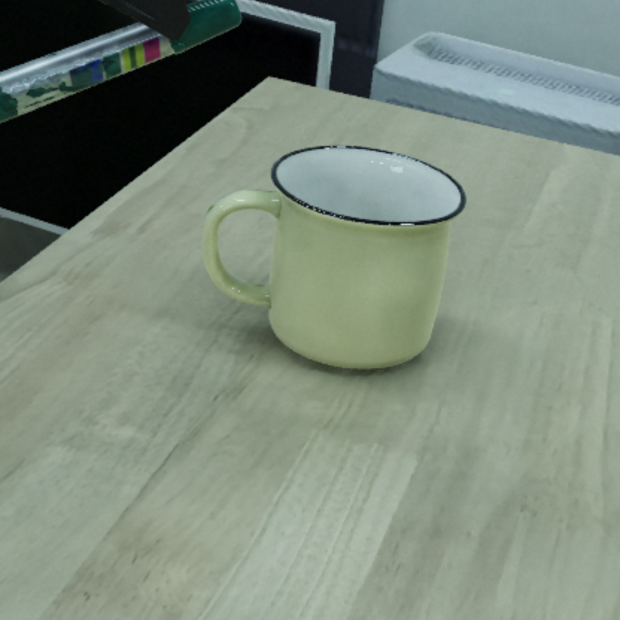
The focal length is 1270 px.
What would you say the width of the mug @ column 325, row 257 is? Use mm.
120

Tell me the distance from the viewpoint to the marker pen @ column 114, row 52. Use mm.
547

